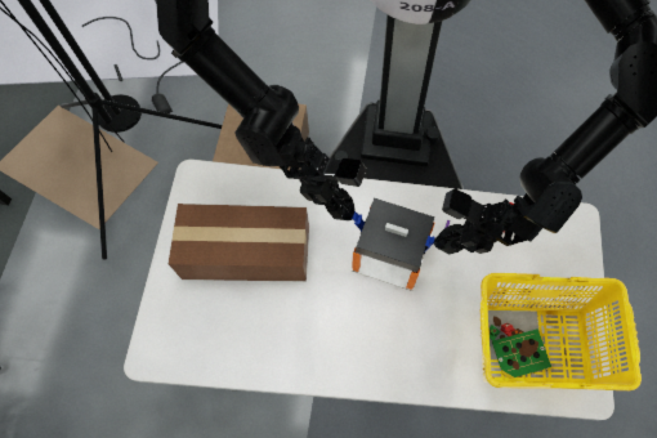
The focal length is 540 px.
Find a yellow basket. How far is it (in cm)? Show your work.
Pixel: (618, 380)
Opposite edges: (480, 330), (637, 333)
Size in pixels = √((637 − 480)² + (333 − 330)²) = 157 px
Physical size ≈ 36.5 cm
Distance from the camera = focal length × physical size ÷ size in pixels = 540 × 36.5 ÷ 157 = 125.5 cm
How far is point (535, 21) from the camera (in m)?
2.737
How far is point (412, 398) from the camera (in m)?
1.320
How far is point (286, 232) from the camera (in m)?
1.324
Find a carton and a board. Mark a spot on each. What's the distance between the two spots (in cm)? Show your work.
Carton: at (244, 245), depth ≈ 130.1 cm
Board: at (531, 358), depth ≈ 137.5 cm
Difference across the image ≈ 76.0 cm
Depth difference = 137.5 − 130.1 = 7.4 cm
Straight-line distance = √(difference across the image² + depth difference²) = √(76.0² + 7.4²) = 76.4 cm
